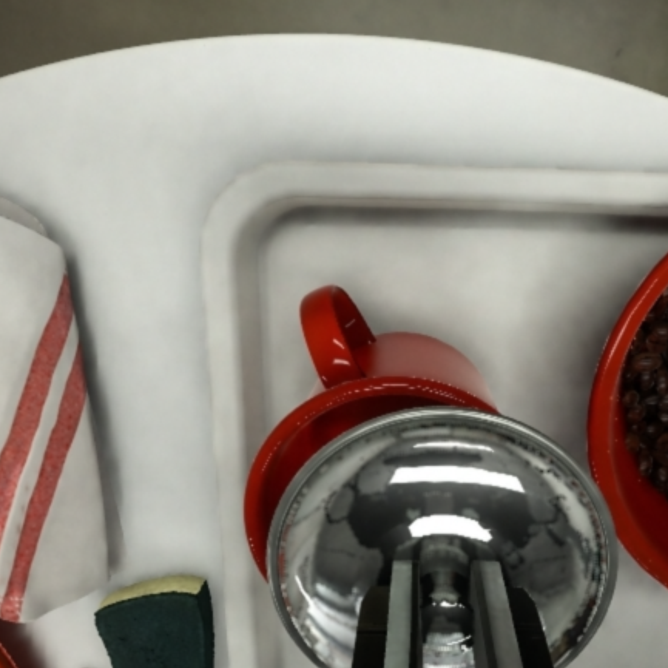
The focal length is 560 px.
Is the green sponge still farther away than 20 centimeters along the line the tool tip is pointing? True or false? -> False
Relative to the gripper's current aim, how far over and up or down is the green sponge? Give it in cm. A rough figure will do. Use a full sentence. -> You point straight at the green sponge after moving 13 centimeters to the left and 11 centimeters down.
